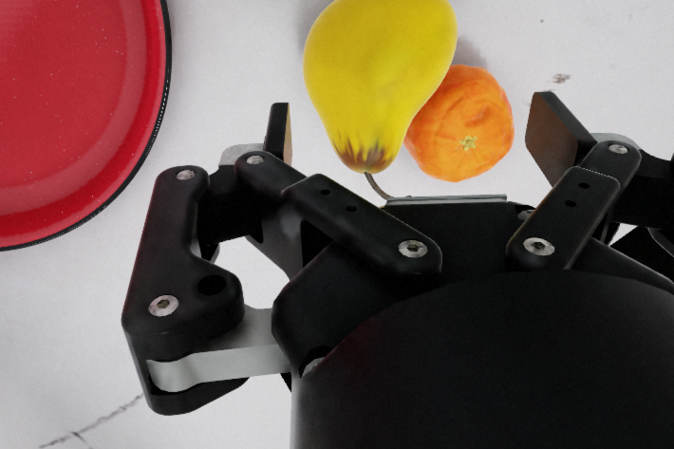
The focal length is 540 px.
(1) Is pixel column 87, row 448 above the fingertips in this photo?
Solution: No
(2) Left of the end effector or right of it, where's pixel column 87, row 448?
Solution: Left
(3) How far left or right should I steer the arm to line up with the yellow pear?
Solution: Left by 0.8 centimeters
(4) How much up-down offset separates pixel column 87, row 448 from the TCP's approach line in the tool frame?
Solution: Down by 30.1 centimeters
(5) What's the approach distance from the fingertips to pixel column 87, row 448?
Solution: Roughly 4.3 centimeters
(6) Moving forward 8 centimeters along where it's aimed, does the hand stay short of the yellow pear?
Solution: No
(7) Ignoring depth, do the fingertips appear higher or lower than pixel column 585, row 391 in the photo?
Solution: Higher
